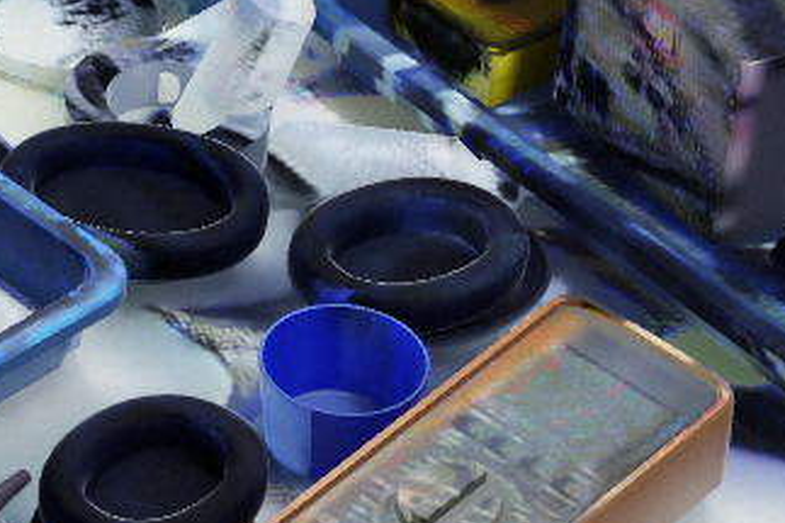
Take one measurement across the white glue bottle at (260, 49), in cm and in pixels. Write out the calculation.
Real span ~ 3.3 cm
Edge pixels: (220, 26), (291, 66)
Apparent span = sqrt((291 - 220)**2 + (66 - 26)**2) = 81 px
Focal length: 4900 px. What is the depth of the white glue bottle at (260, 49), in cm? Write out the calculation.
Depth = focal length * real span / apparent span = 4900 * 3.3 / 81 = 199.6 cm
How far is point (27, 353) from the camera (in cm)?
184.5
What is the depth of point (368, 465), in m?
1.816
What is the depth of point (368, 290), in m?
1.906
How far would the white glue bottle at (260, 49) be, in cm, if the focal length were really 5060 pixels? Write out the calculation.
Depth = focal length * real span / apparent span = 5060 * 3.3 / 81 = 206.1 cm
